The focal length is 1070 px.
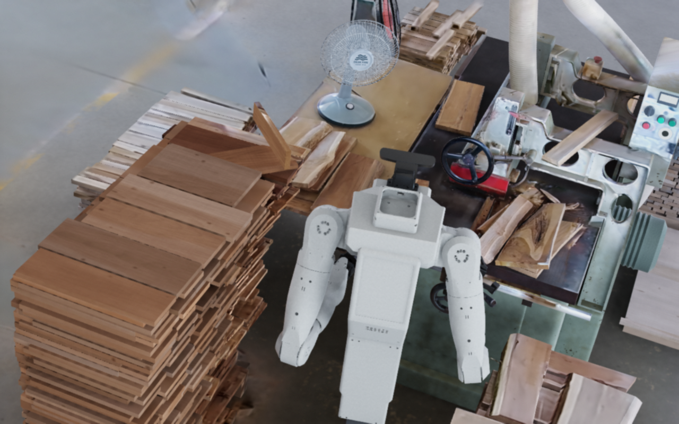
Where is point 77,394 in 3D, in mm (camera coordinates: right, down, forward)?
(-869, 606, 3543)

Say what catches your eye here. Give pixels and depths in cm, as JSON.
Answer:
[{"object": "brown plank", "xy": [460, 118], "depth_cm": 500.5}, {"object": "fan", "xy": [369, 58], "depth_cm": 467.8}, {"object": "wide plank", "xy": [526, 254], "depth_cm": 412.2}]

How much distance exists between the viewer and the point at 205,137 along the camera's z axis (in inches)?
159.49

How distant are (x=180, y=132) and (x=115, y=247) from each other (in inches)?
29.61

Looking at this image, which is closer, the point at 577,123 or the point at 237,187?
the point at 237,187

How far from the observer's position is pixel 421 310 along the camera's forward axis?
15.103 ft

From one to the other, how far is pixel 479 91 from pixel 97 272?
98.73 inches

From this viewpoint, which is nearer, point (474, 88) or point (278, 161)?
point (278, 161)

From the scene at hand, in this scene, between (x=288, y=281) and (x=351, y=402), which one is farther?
(x=288, y=281)

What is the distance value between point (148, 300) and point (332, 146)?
1595 millimetres

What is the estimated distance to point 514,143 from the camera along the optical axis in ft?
14.740

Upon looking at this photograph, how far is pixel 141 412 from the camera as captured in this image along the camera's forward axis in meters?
3.460

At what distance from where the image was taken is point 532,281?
4.138 metres

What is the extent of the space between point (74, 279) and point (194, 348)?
2.008 ft

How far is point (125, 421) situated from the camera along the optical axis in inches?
137.65

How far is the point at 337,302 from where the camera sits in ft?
12.095

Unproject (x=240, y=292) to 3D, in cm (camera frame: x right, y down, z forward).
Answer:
(-39.2, 31.6, 421.0)

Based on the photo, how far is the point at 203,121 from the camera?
4.185 metres
